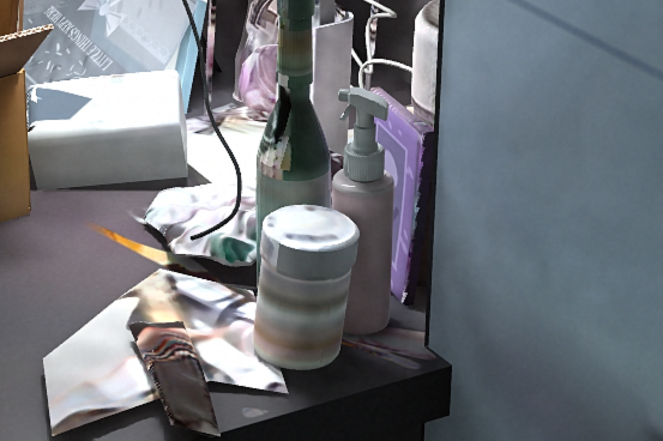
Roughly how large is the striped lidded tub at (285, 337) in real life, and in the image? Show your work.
Actual size ~ 11.1 cm
Edges: (291, 369), (314, 205)
Size in pixels = sqrt((314 - 291)**2 + (369 - 205)**2) = 166 px
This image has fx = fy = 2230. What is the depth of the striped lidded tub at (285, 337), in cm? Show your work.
Distance = focal length * actual size / size in pixels = 2230 * 11.1 / 166 = 149.1 cm
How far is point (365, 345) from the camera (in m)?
1.532
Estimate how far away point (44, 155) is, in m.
1.726
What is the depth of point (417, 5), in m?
1.891
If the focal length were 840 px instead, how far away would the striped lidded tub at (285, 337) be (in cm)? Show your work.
Distance = focal length * actual size / size in pixels = 840 * 11.1 / 166 = 56.2 cm
